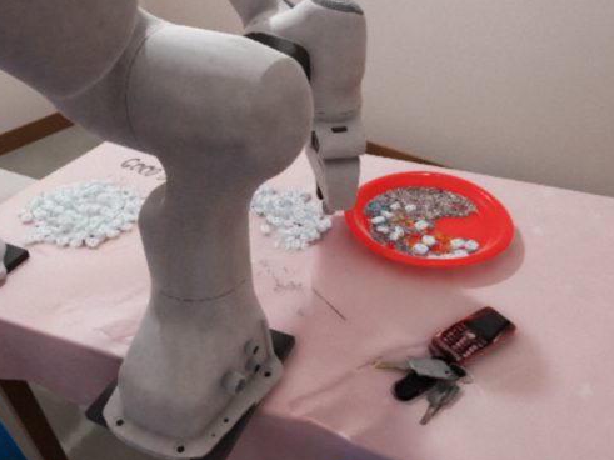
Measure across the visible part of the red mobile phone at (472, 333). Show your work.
Real size ≈ 5.4 cm
Edges: (464, 318), (483, 353)
Size in the image = √((483 − 464)² + (353 − 318)²) = 40 px
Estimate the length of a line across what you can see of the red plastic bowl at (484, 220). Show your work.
Real size ≈ 26.7 cm
Edges: (345, 219), (512, 219)
Size in the image = 512 − 345 = 167 px
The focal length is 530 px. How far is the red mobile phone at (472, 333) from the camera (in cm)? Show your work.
Depth = focal length × real size ÷ size in the image = 530 × 5.4 ÷ 40 = 71.5 cm
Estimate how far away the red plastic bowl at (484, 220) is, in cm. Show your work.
Depth = focal length × real size ÷ size in the image = 530 × 26.7 ÷ 167 = 84.7 cm
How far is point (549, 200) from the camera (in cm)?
94.2
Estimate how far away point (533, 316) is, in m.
0.728
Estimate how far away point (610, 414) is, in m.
0.608
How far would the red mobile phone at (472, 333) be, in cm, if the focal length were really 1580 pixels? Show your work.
Depth = focal length × real size ÷ size in the image = 1580 × 5.4 ÷ 40 = 213.3 cm
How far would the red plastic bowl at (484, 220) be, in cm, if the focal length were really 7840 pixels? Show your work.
Depth = focal length × real size ÷ size in the image = 7840 × 26.7 ÷ 167 = 1253.5 cm
